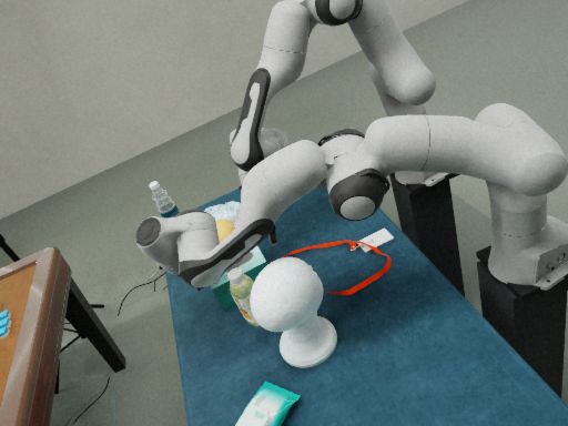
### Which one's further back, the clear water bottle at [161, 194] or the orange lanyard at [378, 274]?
Comparing the clear water bottle at [161, 194] with the orange lanyard at [378, 274], the object at greater depth is the clear water bottle.

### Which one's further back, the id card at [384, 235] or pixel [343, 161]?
Comparing the id card at [384, 235] with pixel [343, 161], the object at greater depth is the id card at [384, 235].

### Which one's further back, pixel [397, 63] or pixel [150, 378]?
Comparing pixel [397, 63] with pixel [150, 378], the object at greater depth is pixel [150, 378].

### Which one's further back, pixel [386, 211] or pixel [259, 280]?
Comparing pixel [386, 211] with pixel [259, 280], the object at greater depth is pixel [386, 211].

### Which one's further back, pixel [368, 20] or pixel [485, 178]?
Comparing pixel [368, 20] with pixel [485, 178], the object at greater depth is pixel [368, 20].

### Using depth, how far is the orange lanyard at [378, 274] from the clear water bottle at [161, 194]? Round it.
distance from the orange lanyard at [378, 274] to the clear water bottle at [161, 194] is roughly 0.8 m

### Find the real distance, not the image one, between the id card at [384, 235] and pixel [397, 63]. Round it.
The distance from the id card at [384, 235] to pixel [397, 63] is 0.5 m.

